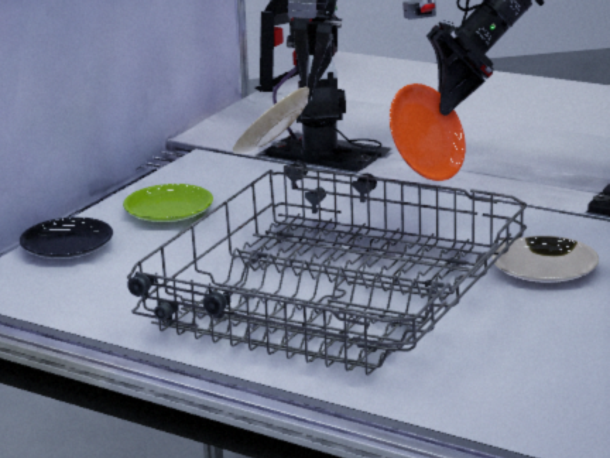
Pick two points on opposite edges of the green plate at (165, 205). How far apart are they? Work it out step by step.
Real size ≈ 15.0 cm
Opposite edges: (123, 202), (211, 202)
Size in pixels = 211 - 123 = 88 px
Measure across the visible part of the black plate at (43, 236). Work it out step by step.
Real size ≈ 15.0 cm
Opposite edges: (19, 241), (112, 234)
Size in pixels = sqrt((112 - 19)^2 + (241 - 234)^2) = 93 px
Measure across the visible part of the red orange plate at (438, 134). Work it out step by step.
Real size ≈ 15.1 cm
Opposite edges: (404, 86), (450, 177)
Size in pixels = sqrt((450 - 404)^2 + (177 - 86)^2) = 102 px
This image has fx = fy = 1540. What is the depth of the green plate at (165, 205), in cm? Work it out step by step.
Distance = focal length * real size / size in pixels = 1540 * 15.0 / 88 = 262.5 cm
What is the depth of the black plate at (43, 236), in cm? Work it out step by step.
Distance = focal length * real size / size in pixels = 1540 * 15.0 / 93 = 248.4 cm
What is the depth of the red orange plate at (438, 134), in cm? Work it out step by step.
Distance = focal length * real size / size in pixels = 1540 * 15.1 / 102 = 228.0 cm
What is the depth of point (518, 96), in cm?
296.6
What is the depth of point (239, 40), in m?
3.072
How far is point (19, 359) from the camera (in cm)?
221.5
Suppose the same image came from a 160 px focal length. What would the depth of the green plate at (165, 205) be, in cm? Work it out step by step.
Distance = focal length * real size / size in pixels = 160 * 15.0 / 88 = 27.3 cm
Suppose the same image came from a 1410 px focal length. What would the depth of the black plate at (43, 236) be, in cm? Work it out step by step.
Distance = focal length * real size / size in pixels = 1410 * 15.0 / 93 = 227.4 cm
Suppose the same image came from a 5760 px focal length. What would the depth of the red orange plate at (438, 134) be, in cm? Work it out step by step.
Distance = focal length * real size / size in pixels = 5760 * 15.1 / 102 = 852.7 cm
